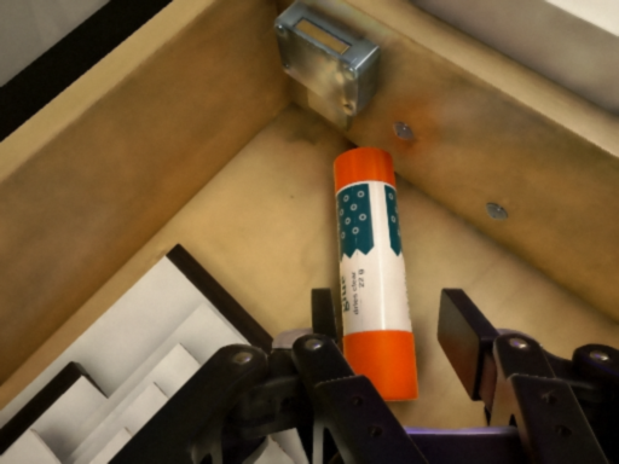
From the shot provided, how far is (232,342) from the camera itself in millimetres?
181

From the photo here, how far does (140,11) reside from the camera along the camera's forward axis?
117.5cm

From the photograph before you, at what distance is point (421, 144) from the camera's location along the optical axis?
18.4 cm

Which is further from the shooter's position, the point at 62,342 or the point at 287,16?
the point at 62,342

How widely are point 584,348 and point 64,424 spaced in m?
0.183

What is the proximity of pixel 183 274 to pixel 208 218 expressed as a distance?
0.033m

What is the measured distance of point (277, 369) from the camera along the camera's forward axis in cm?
11.7

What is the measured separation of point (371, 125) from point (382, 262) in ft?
0.216

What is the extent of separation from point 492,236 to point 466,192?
0.027 meters

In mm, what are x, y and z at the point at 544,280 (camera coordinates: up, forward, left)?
(-21, 194, -103)

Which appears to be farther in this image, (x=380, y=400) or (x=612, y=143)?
(x=612, y=143)

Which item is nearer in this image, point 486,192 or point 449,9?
point 449,9

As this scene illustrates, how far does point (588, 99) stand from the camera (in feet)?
0.427

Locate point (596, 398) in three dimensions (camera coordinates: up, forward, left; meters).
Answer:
(-0.042, 0.112, -0.072)

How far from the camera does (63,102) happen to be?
14.3 cm

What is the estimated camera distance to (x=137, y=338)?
0.617 ft

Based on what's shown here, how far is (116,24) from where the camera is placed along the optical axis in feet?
3.755
